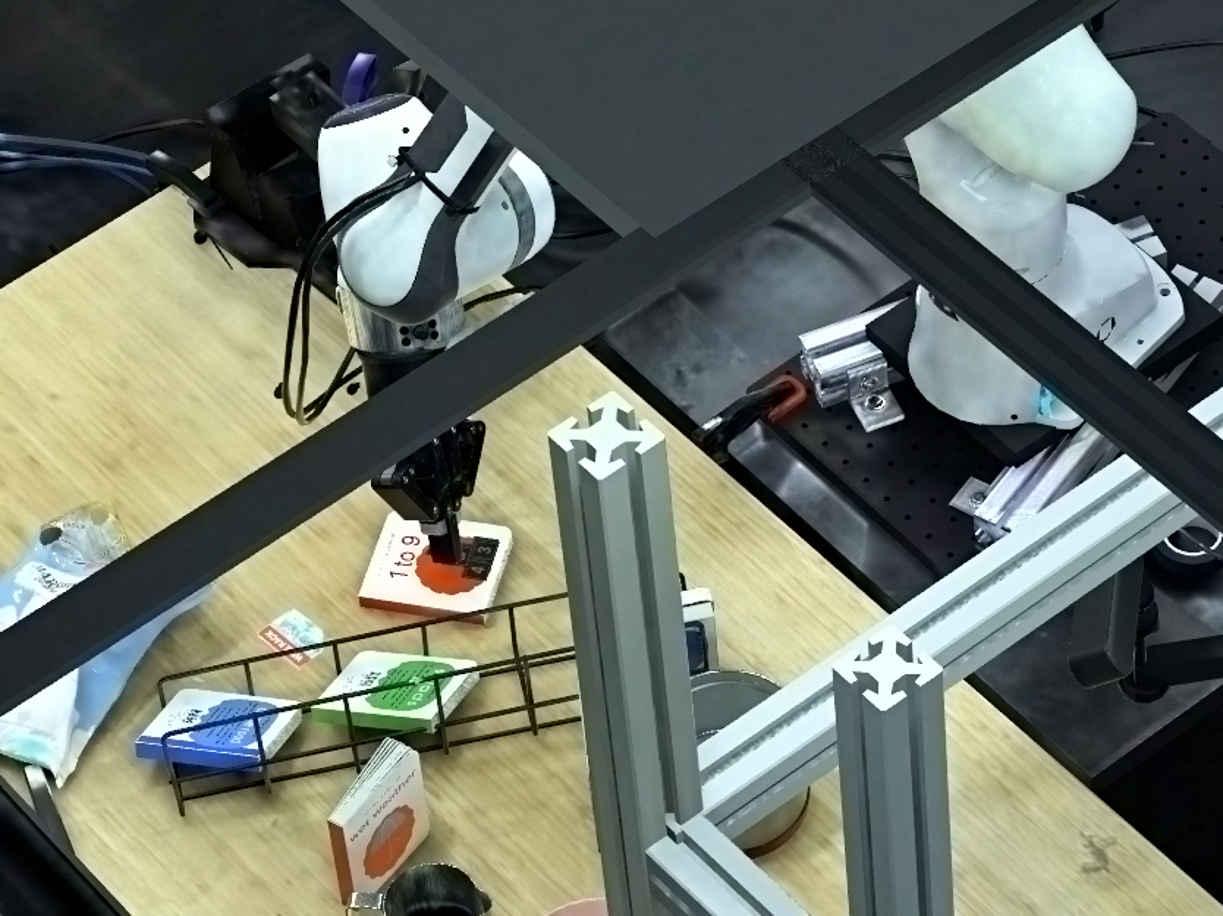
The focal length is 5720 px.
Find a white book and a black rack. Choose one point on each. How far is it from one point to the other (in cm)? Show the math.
White book: at (360, 837), depth ~ 412.5 cm
Black rack: at (412, 682), depth ~ 417.2 cm
Difference in the image plane ~ 11.5 cm
Depth difference = 417.2 - 412.5 = 4.7 cm
Straight-line distance = sqrt(difference in the image plane**2 + depth difference**2) = sqrt(11.5**2 + 4.7**2) = 12.4 cm
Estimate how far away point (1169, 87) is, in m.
4.749
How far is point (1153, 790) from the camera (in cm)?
515.7
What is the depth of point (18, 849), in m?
3.736
